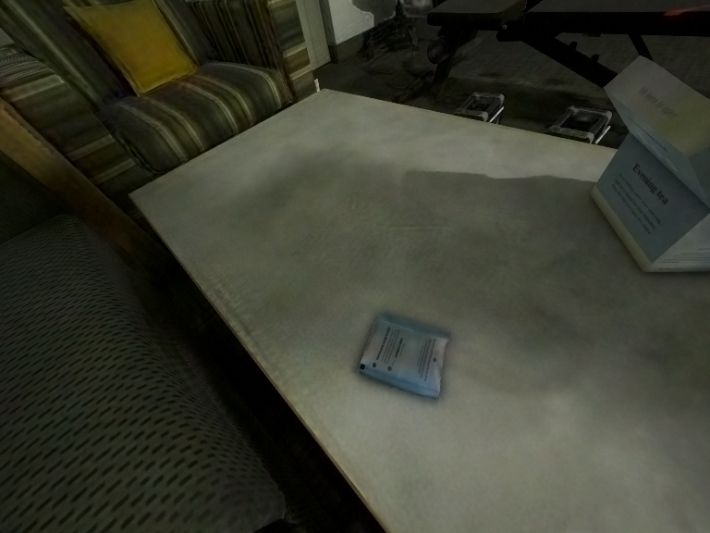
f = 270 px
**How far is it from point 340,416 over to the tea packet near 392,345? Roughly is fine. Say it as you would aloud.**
eight centimetres

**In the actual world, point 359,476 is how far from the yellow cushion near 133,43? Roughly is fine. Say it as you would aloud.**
one hundred forty-two centimetres

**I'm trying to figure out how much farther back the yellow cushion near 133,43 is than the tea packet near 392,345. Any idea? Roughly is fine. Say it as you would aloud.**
sixty-seven centimetres

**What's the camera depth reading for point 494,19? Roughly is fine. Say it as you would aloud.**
one hundred eight centimetres

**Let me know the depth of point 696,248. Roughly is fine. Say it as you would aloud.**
twenty-four centimetres

